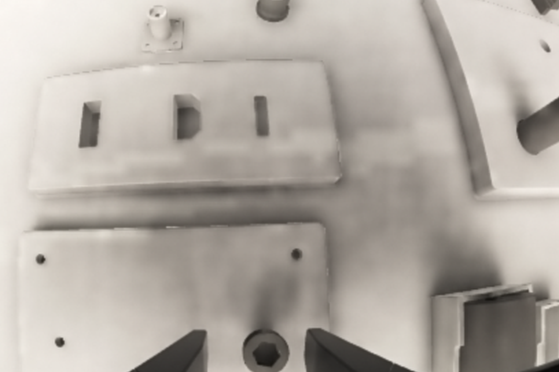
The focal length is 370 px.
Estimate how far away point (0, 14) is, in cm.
15.4
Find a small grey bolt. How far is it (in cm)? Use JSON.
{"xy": [258, 347], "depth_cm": 10.0}
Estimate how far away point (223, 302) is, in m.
0.116
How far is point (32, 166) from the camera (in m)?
0.127
